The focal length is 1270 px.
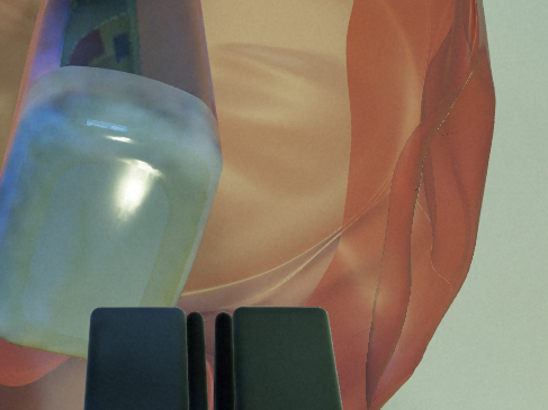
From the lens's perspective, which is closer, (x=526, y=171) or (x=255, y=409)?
(x=255, y=409)

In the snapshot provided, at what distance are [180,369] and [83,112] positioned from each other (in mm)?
161

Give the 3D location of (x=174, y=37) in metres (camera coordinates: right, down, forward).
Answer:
(-0.021, -0.036, 0.268)

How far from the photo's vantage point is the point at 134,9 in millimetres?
272

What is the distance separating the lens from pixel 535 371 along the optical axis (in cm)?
39.9

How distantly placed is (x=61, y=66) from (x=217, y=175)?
37 mm

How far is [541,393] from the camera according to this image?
405mm

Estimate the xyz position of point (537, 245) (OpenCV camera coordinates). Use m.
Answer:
(0.076, 0.012, 0.374)

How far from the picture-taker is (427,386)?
40.0 cm

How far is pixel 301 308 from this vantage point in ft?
0.269

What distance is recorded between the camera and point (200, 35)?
11.04 inches

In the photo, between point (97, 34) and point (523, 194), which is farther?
point (523, 194)

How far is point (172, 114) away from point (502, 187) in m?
0.149

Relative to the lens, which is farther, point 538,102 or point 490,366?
point 490,366

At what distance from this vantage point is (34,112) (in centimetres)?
23.4

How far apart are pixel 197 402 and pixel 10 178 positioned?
17.2cm

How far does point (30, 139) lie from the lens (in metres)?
0.234
